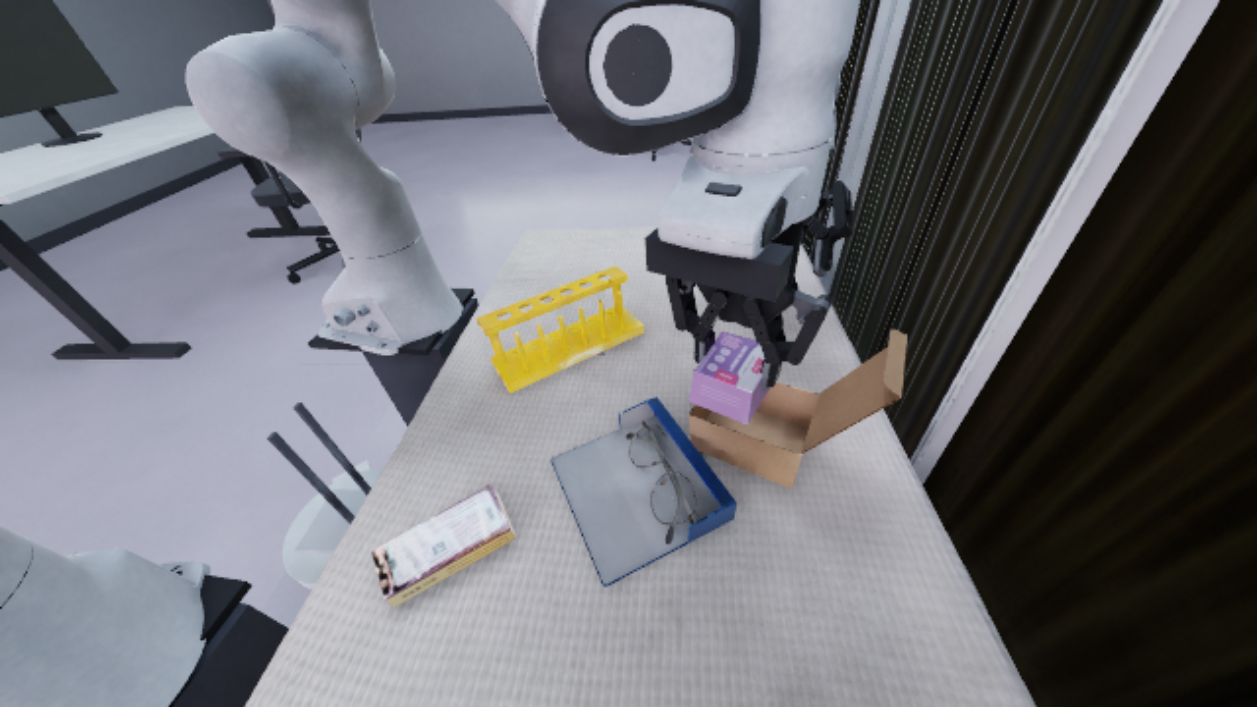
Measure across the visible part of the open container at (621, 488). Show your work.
Physical size ≈ 14.2 cm
Opposite edges: (575, 520), (700, 453)
Size in pixels = √((700 − 575)² + (520 − 453)²) = 142 px
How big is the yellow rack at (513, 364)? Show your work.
Physical size ≈ 20.5 cm
Opposite edges: (493, 355), (622, 307)
Size in pixels = √((622 − 493)² + (355 − 307)²) = 138 px
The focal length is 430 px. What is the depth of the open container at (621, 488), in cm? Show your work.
Distance from the camera = focal length × physical size / size in pixels = 430 × 14.2 / 142 = 43.0 cm
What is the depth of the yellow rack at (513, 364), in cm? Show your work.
Distance from the camera = focal length × physical size / size in pixels = 430 × 20.5 / 138 = 63.9 cm
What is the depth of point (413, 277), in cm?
63.0
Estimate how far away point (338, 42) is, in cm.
48.1
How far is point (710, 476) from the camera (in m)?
0.425
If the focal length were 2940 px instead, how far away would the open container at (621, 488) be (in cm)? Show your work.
Distance from the camera = focal length × physical size / size in pixels = 2940 × 14.2 / 142 = 294.0 cm
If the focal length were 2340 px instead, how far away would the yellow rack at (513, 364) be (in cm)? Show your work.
Distance from the camera = focal length × physical size / size in pixels = 2340 × 20.5 / 138 = 347.6 cm
